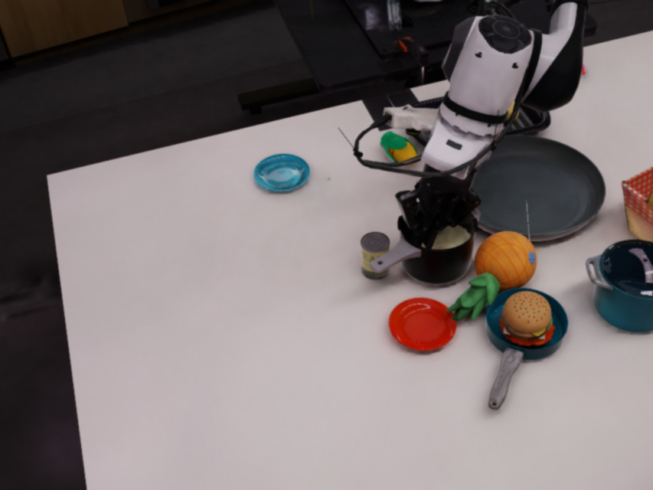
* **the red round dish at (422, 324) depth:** 1.21 m.
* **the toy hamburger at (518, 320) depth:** 1.13 m.
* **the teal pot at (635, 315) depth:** 1.15 m.
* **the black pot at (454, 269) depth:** 1.23 m.
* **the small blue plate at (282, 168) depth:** 1.48 m.
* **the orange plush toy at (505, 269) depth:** 1.19 m.
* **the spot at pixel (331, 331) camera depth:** 1.21 m.
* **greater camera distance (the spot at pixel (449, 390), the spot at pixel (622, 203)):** The spot at pixel (622, 203).
